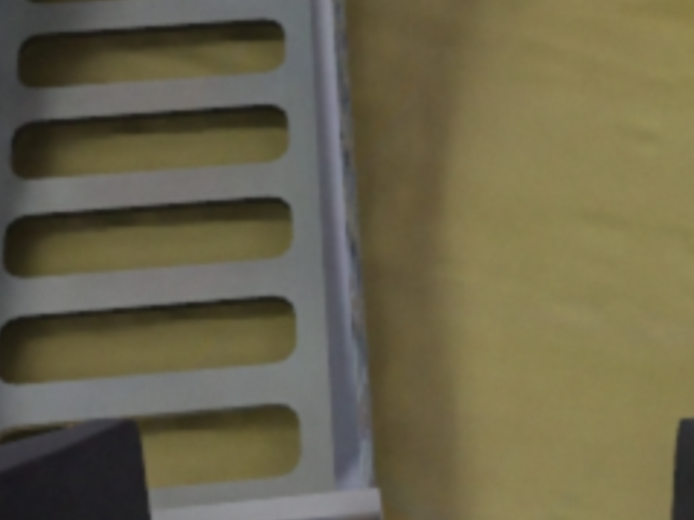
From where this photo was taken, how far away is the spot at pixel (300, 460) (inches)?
Depth: 10.2 inches.
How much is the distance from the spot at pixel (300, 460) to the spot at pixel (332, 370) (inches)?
I'd say 3.3 inches.
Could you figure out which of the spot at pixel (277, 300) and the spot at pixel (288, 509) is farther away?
The spot at pixel (277, 300), it's more distant.
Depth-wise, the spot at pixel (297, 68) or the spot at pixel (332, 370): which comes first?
Closer: the spot at pixel (332, 370)
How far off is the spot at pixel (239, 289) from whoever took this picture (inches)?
Estimated at 11.0 inches.
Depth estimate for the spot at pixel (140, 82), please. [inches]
12.1 inches or so.
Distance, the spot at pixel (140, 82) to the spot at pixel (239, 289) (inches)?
They're about 2.2 inches apart.
